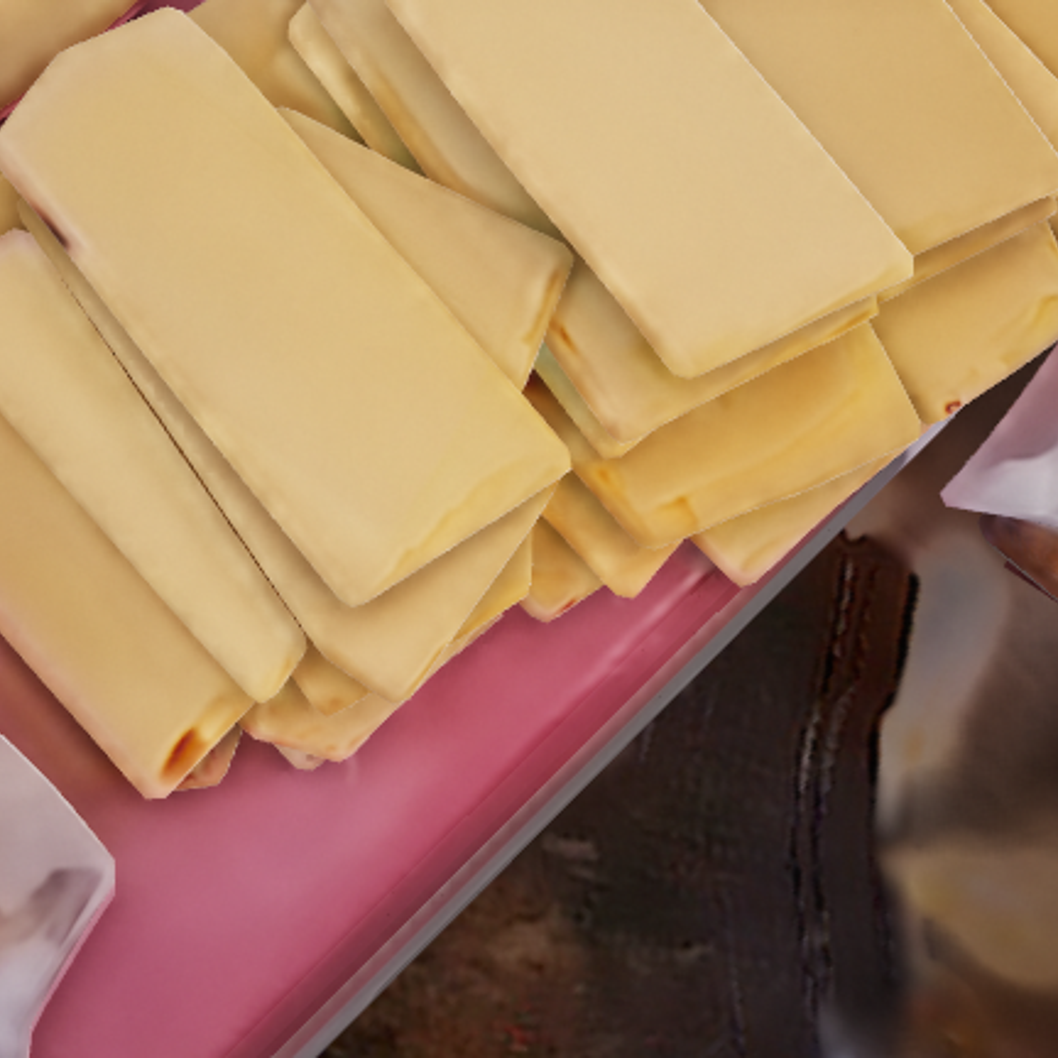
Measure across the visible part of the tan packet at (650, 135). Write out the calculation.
Actual size: about 11.6 cm
Opposite edges: (549, 217), (746, 59)
Size in the image = sqrt((746 - 549)^2 + (217 - 59)^2) = 253 px
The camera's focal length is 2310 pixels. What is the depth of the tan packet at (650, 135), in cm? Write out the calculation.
Distance = focal length * actual size / size in the image = 2310 * 11.6 / 253 = 105.9 cm
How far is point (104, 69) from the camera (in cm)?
106.1
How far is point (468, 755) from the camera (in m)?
1.039
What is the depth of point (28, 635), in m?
1.044
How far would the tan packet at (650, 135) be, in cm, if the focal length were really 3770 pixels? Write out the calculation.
Distance = focal length * actual size / size in the image = 3770 * 11.6 / 253 = 172.9 cm
